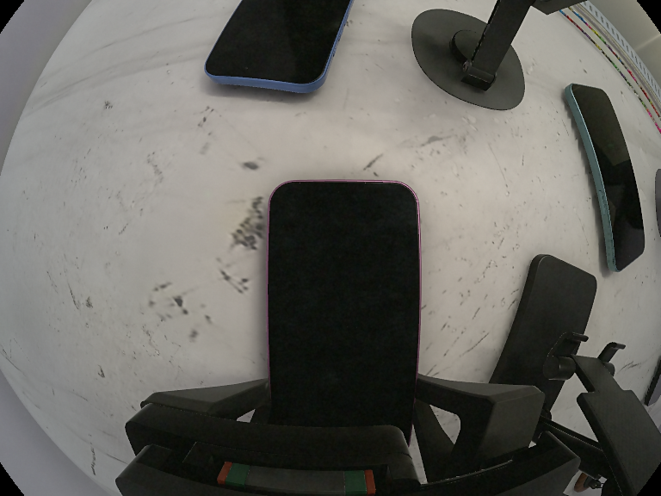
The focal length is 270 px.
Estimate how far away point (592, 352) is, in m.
0.134
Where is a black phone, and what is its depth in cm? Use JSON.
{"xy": [367, 244], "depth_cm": 12.1}
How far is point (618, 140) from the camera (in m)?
0.118
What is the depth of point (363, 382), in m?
0.115
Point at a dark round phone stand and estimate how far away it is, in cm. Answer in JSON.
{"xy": [454, 45], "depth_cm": 12.1}
